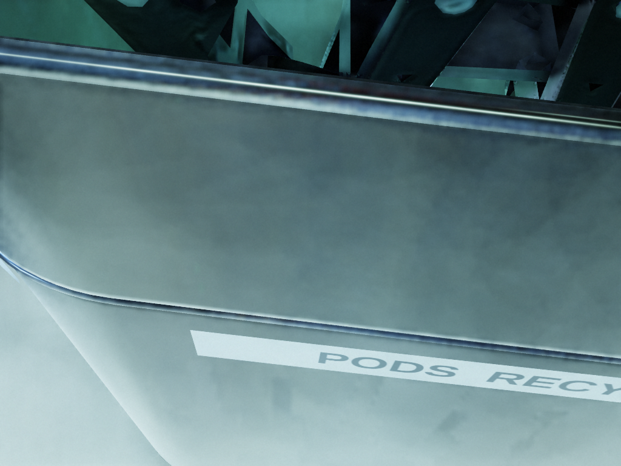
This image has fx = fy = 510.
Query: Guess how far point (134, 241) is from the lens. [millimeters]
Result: 68
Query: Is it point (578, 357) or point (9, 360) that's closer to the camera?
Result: point (578, 357)
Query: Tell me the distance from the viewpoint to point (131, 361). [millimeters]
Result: 107
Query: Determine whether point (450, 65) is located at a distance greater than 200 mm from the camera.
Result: no
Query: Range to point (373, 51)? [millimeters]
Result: 88
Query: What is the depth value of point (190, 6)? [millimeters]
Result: 80
